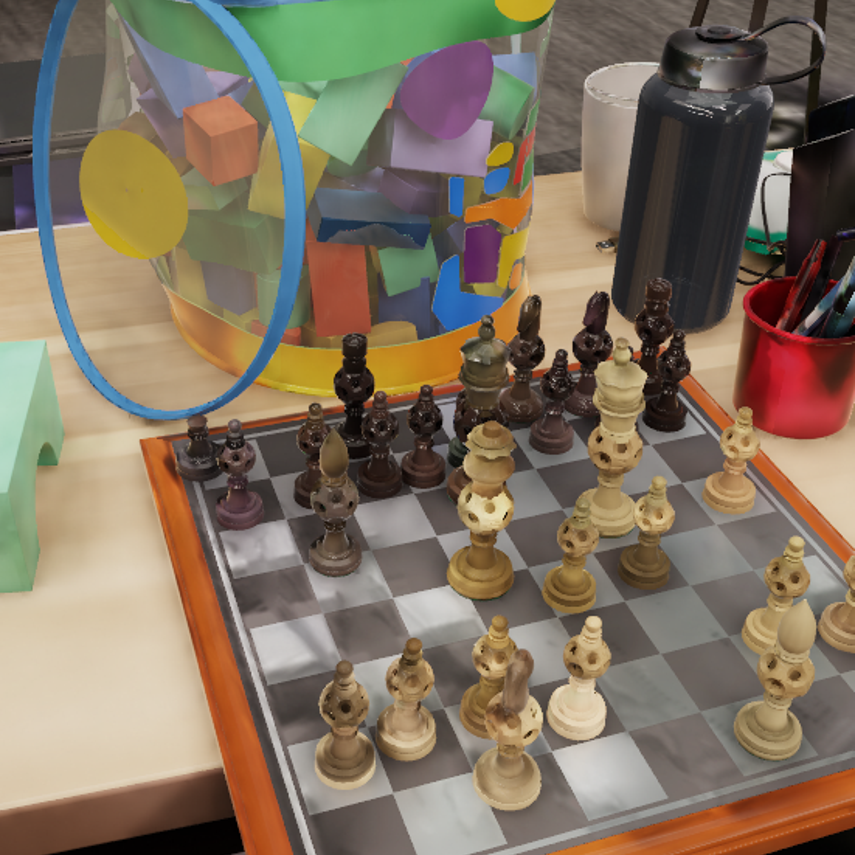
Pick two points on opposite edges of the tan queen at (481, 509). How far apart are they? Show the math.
Actual span ~ 2.9 cm
Edge pixels: (457, 509), (513, 511)
Span in pixels = sqrt((513 - 457)**2 + (511 - 509)**2) = 56 px
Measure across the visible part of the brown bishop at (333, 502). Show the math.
Actual span ~ 2.5 cm
Edge pixels: (310, 502), (358, 502)
Span in pixels = 358 - 310 = 48 px
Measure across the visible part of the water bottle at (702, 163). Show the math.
Actual span ~ 9.1 cm
Edge pixels: (633, 137), (757, 184)
Span in pixels = sqrt((757 - 633)**2 + (184 - 137)**2) = 133 px
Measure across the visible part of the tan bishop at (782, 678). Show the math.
Actual span ~ 2.5 cm
Edge pixels: (757, 670), (809, 687)
Span in pixels = sqrt((809 - 757)**2 + (687 - 670)**2) = 55 px
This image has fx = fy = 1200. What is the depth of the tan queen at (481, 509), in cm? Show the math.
Distance from the camera = focal length * actual span / span in pixels = 1200 * 2.9 / 56 = 62.1 cm
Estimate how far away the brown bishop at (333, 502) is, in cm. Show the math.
Distance from the camera = focal length * actual span / span in pixels = 1200 * 2.5 / 48 = 62.5 cm
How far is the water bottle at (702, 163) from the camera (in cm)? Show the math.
Distance from the camera = focal length * actual span / span in pixels = 1200 * 9.1 / 133 = 82.1 cm
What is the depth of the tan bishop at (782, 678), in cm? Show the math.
Distance from the camera = focal length * actual span / span in pixels = 1200 * 2.5 / 55 = 54.5 cm
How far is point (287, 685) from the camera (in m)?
0.60
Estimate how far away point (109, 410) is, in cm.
82.0
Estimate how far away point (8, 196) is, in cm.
139.4
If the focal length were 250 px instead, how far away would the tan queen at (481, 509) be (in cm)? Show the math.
Distance from the camera = focal length * actual span / span in pixels = 250 * 2.9 / 56 = 12.9 cm
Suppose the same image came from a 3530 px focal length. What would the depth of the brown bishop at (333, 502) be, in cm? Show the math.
Distance from the camera = focal length * actual span / span in pixels = 3530 * 2.5 / 48 = 183.9 cm
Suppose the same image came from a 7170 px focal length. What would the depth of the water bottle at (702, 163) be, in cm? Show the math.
Distance from the camera = focal length * actual span / span in pixels = 7170 * 9.1 / 133 = 490.6 cm
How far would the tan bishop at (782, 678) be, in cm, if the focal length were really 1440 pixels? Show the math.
Distance from the camera = focal length * actual span / span in pixels = 1440 * 2.5 / 55 = 65.5 cm
